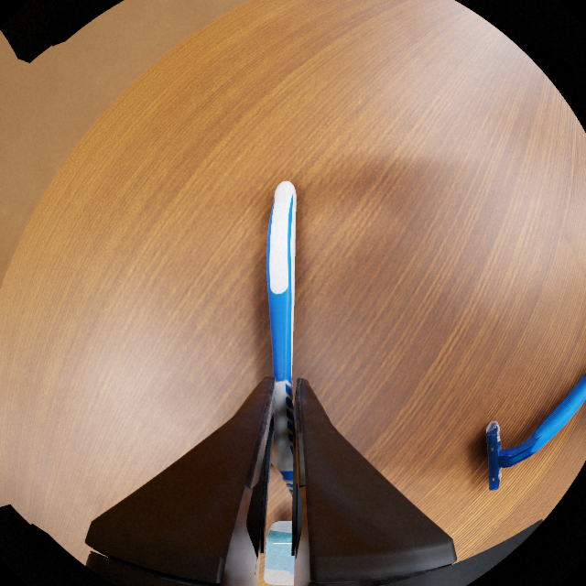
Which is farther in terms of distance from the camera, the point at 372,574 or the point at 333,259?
the point at 333,259

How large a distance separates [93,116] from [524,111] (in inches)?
11.56

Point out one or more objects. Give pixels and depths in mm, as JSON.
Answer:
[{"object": "blue razor", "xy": [548, 428], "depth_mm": 82}]

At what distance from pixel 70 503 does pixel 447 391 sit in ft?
0.86

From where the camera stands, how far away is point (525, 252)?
10.5 cm

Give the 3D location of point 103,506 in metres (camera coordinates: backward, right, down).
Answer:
(-0.108, -0.126, 0.141)

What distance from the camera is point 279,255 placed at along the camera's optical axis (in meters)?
0.10

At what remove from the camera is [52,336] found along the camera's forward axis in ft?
0.38

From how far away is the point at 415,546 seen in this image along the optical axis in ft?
0.07

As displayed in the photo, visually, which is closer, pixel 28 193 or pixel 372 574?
pixel 372 574

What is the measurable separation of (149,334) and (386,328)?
105 millimetres

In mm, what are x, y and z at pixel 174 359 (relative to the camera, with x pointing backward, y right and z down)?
(-111, -53, 30)

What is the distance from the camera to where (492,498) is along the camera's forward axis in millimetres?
97

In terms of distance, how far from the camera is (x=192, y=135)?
0.386 feet

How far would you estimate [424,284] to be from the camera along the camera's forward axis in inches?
4.23

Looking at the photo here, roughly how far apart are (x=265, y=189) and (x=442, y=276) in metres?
0.09

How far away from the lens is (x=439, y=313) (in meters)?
0.11

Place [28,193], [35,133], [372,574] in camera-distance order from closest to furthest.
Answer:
[372,574] → [35,133] → [28,193]
